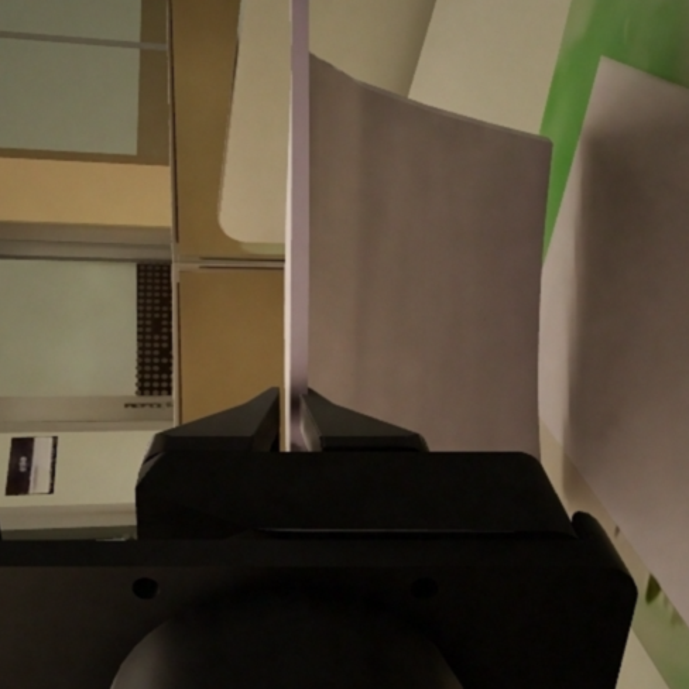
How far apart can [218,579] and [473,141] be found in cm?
31.3

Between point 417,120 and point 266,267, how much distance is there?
738mm

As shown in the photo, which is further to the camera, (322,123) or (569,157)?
(569,157)

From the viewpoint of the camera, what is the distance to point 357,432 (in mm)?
140

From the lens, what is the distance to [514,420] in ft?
1.427

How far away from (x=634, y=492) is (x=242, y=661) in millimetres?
342

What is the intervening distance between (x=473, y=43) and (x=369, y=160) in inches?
17.93

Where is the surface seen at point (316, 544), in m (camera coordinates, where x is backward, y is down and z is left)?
(-0.112, 0.029, 0.004)

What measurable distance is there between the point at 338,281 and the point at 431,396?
103mm

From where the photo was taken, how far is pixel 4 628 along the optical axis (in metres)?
0.110

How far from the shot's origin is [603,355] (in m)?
0.425

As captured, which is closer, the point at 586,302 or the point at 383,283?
the point at 383,283

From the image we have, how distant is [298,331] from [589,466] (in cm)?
29.3

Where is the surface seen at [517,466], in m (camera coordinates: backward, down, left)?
(-0.130, 0.021, -0.029)

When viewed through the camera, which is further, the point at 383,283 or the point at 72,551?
the point at 383,283

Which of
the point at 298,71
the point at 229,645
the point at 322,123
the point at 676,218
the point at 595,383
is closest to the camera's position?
the point at 229,645

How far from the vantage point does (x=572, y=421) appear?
454 millimetres

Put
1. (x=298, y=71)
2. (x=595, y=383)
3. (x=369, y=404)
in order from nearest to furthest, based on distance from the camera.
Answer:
(x=298, y=71) < (x=369, y=404) < (x=595, y=383)

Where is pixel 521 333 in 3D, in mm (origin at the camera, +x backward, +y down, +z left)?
(-437, -6, -100)

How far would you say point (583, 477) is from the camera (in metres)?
0.441

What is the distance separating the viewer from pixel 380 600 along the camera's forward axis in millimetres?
111

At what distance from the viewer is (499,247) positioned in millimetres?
413

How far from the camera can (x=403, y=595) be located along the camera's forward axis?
11.1cm
